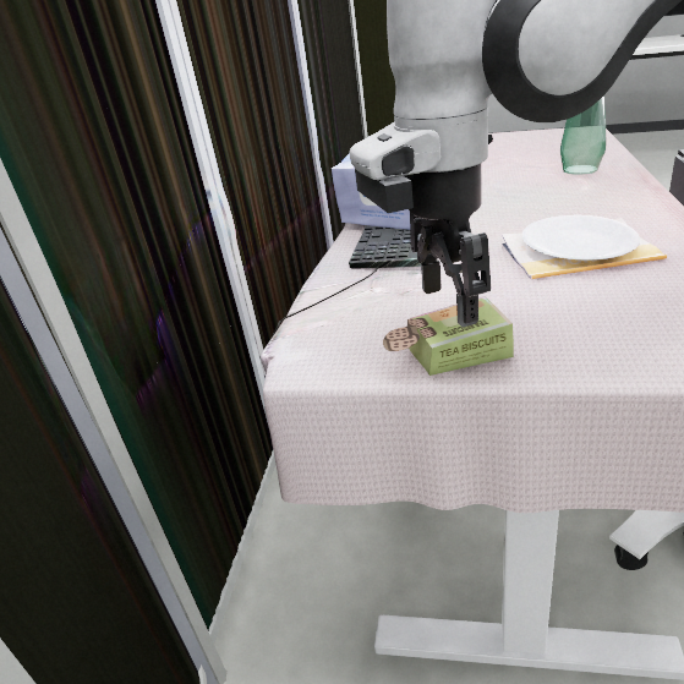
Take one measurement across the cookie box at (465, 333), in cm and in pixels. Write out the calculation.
Actual span ≈ 14.3 cm
Opposite edges: (388, 351), (512, 323)
Apparent span = √((512 - 388)² + (351 - 323)²) = 127 px
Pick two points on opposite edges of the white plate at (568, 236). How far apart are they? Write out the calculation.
Actual span ≈ 17.5 cm
Opposite edges: (522, 237), (639, 237)
Apparent span = 639 - 522 = 117 px
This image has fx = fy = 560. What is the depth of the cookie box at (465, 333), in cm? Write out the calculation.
Depth = focal length · actual span / apparent span = 560 · 14.3 / 127 = 63.1 cm
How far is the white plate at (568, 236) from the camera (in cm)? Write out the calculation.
Depth = focal length · actual span / apparent span = 560 · 17.5 / 117 = 83.8 cm
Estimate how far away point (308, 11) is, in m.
1.55
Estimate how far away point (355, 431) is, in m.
0.66
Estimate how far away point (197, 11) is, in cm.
108.9
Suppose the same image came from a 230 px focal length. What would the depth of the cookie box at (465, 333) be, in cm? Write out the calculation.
Depth = focal length · actual span / apparent span = 230 · 14.3 / 127 = 25.9 cm
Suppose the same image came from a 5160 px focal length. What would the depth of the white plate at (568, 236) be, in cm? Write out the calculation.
Depth = focal length · actual span / apparent span = 5160 · 17.5 / 117 = 771.8 cm
